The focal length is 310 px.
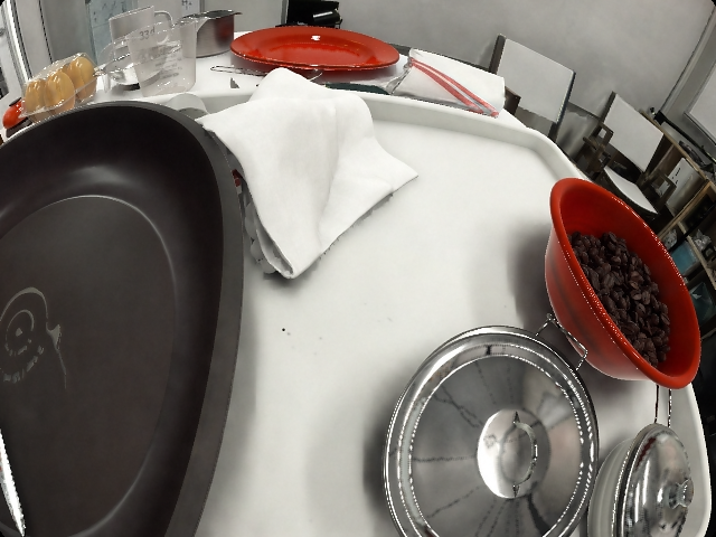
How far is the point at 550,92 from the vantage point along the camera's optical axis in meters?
1.108

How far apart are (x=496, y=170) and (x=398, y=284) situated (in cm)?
17.4

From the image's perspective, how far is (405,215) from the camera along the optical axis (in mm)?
197

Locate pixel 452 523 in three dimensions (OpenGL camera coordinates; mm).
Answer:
(30, -81, -71)

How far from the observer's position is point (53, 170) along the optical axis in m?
0.147

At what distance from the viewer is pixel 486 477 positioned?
0.079m

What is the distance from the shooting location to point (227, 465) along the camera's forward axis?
0.326 ft

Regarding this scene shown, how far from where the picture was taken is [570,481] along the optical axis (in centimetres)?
8.0

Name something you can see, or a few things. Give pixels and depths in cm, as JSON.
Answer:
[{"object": "furniture", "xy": [621, 188], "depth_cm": 113.1}, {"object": "red bowl", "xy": [580, 298], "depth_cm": 12.7}, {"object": "lidded metal cookware", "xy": [640, 468], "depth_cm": 8.6}, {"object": "white towel", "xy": [314, 131], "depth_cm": 14.5}, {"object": "red plate", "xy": [295, 43], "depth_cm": 41.8}]

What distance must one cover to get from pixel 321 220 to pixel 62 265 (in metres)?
0.170

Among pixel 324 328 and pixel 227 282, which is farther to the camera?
pixel 324 328

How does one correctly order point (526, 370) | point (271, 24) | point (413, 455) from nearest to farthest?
point (413, 455) < point (526, 370) < point (271, 24)

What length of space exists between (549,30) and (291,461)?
1.768 metres

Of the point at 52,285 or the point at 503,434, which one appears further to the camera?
the point at 52,285

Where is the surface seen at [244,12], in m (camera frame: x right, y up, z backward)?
(-0.469, 1.055, -0.889)

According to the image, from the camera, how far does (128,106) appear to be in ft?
0.459

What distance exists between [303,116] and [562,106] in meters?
1.616

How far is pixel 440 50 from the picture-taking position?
1104 millimetres
